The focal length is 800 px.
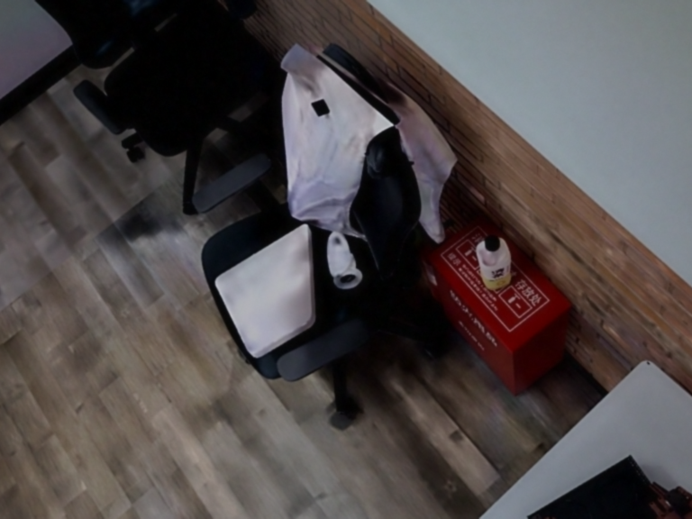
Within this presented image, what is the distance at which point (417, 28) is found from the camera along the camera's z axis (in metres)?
1.339

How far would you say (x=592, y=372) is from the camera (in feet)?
7.986

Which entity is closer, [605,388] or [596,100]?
[596,100]

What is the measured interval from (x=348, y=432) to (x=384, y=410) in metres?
0.137

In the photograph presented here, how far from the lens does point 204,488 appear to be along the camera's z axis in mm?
2652

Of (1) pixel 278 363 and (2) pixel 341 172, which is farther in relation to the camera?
(1) pixel 278 363

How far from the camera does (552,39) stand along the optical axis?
989 mm

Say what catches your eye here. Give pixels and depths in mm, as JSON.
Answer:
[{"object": "red fire equipment box", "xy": [510, 346], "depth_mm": 2090}, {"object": "tall drink bottle", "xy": [495, 275], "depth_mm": 2053}, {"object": "chair", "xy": [203, 87], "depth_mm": 2711}]

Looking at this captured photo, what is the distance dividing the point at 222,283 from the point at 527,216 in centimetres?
85.7

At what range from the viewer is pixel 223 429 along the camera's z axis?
2717mm

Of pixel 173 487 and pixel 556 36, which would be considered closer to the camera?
pixel 556 36

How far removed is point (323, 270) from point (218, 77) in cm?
81.8

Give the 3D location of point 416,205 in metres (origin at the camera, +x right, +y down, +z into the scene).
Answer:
(0.159, -0.121, 1.815)

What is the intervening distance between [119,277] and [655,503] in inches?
83.54

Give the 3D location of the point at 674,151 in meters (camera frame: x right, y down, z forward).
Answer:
(0.380, -0.125, 0.933)

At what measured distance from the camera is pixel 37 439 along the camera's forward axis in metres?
2.844

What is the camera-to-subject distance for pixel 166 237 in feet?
10.034

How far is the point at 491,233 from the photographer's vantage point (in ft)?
7.288
